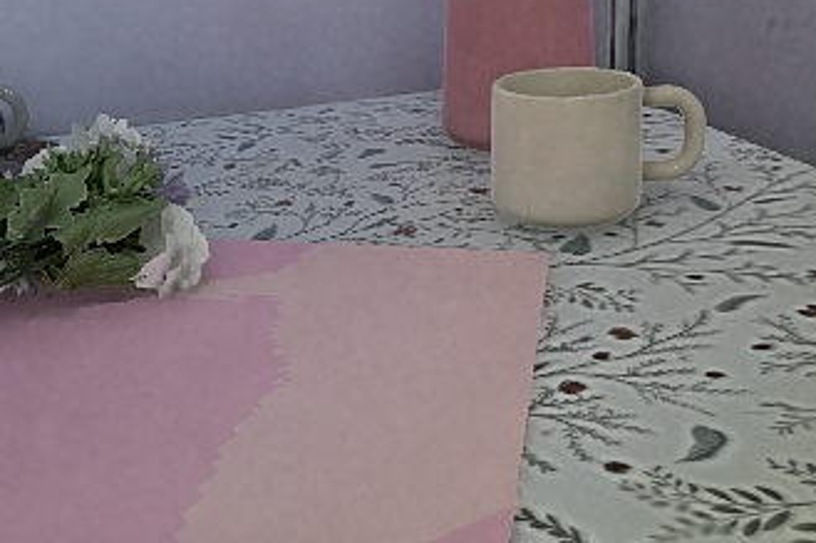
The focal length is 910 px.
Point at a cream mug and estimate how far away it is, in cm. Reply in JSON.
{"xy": [566, 172], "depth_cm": 54.6}
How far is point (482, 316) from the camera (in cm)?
45.5
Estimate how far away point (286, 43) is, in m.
0.928
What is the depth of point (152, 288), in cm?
51.1
